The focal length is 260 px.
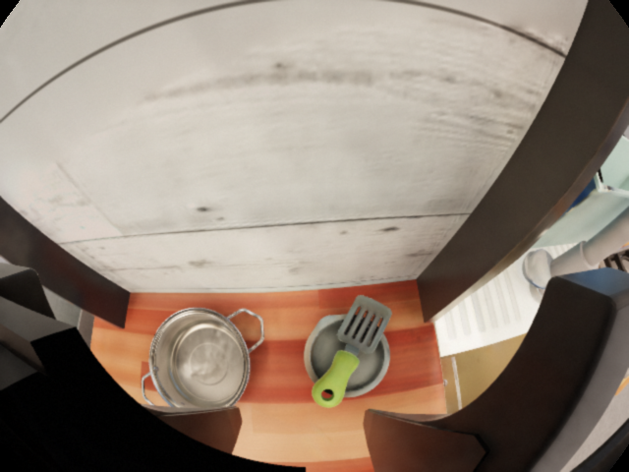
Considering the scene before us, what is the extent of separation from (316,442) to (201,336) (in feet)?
0.48

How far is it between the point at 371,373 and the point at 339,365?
3.8 centimetres

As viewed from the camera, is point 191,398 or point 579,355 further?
point 191,398

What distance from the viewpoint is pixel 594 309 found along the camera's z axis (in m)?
0.01

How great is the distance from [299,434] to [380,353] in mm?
103

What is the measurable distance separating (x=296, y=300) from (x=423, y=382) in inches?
5.71

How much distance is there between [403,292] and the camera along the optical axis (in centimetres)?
24.3

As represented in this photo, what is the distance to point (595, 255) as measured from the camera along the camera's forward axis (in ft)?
0.47

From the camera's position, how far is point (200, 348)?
0.22m

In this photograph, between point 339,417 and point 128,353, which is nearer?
point 339,417

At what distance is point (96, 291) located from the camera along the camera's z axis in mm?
190

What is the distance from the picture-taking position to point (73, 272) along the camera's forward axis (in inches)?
6.32

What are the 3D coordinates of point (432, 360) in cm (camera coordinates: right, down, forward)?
(11.2, 11.7, 20.8)

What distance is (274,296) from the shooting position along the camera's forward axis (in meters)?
0.24

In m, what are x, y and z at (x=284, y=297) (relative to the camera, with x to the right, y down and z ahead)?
(-0.029, 0.059, 0.245)

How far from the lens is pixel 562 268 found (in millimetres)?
186

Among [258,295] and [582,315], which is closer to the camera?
[582,315]
